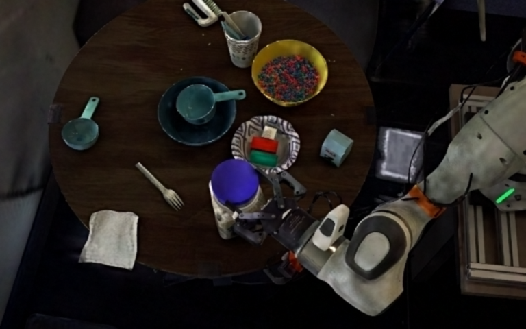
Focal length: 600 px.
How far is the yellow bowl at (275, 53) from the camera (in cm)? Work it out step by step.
Physical span ≈ 16.7 cm
Opposite edges: (265, 47), (314, 96)
Span in pixels = √((314 − 265)² + (96 − 47)²) = 69 px
Distance from the camera = focal length × physical span ÷ span in pixels = 600 × 16.7 ÷ 69 = 145.2 cm
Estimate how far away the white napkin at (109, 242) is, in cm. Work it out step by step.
Physical span ≈ 11.6 cm
Opposite edges: (106, 264), (114, 211)
Span in pixels = √((114 − 106)² + (264 − 211)²) = 54 px
Distance from the camera = focal length × physical span ÷ span in pixels = 600 × 11.6 ÷ 54 = 128.9 cm
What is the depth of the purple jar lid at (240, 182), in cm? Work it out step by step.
Physical span ≈ 9.1 cm
Opposite edges: (210, 182), (258, 182)
Span in pixels = 258 − 210 = 48 px
Distance from the camera = focal length × physical span ÷ span in pixels = 600 × 9.1 ÷ 48 = 113.8 cm
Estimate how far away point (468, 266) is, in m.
1.52
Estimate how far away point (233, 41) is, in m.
1.38
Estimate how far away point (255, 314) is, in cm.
229.9
